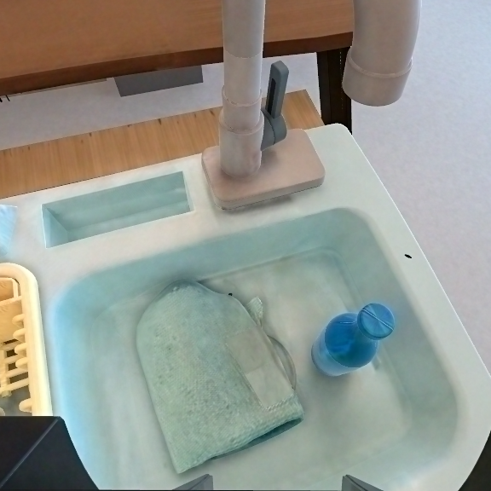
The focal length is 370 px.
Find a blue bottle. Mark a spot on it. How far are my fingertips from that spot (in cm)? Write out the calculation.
Where the fingertips would meet: pixel (277, 484), depth ≈ 14.2 cm
Blue bottle: pixel (345, 351), depth ≈ 20.7 cm
Ahead = object depth - fingertip depth = 20.7 - 14.2 = 6.5 cm
Right of the fingertips ≈ 3.8 cm
Down from the fingertips ≈ -3.2 cm
Distance = √(ahead² + right² + down²) = √(6.5² + 3.8² + (-3.2)²) = 8.2 cm
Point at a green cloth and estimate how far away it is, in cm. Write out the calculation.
Location: (207, 417)
Edges: (180, 279), (242, 449)
Size in pixels = √((242 - 180)² + (449 - 279)²) = 181 px
Physical size ≈ 12.0 cm
Distance = focal length · physical size / size in pixels = 370 · 12.0 / 181 = 24.5 cm
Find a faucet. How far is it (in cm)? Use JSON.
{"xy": [278, 176], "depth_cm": 25.5}
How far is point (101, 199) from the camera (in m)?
0.26
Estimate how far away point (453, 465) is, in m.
0.19
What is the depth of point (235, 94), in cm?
19.4
